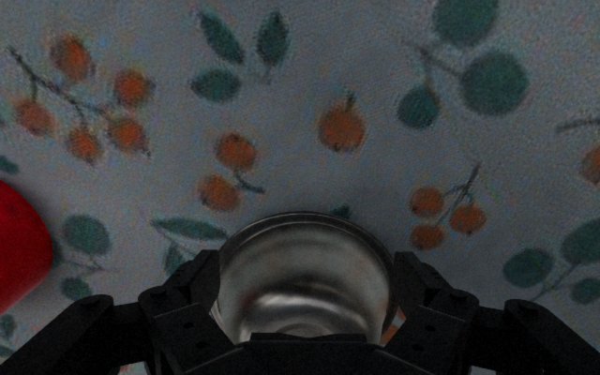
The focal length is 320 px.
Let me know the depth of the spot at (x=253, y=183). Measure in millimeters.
192 millimeters
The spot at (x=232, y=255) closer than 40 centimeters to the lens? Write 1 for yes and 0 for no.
1
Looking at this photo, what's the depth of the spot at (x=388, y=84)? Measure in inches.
6.7 inches
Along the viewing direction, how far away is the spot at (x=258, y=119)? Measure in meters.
0.178 meters
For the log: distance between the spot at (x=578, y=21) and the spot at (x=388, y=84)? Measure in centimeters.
9.5 centimeters
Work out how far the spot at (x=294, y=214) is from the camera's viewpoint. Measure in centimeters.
19.7 centimeters
